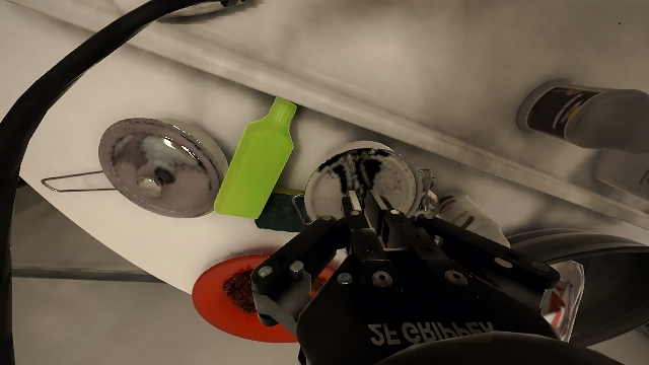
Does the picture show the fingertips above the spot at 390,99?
no
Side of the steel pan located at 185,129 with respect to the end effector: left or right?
left
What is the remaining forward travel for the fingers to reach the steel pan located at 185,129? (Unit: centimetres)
1.8 centimetres
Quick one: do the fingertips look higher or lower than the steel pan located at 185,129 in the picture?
lower
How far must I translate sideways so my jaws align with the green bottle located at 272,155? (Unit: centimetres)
7.6 centimetres to the left
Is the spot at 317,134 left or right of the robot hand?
left
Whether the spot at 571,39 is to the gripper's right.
yes
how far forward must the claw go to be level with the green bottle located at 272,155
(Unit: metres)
0.013 metres
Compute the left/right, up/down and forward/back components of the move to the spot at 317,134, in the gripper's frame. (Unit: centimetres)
3.7 centimetres to the left; 5.3 centimetres up; 3.7 centimetres forward
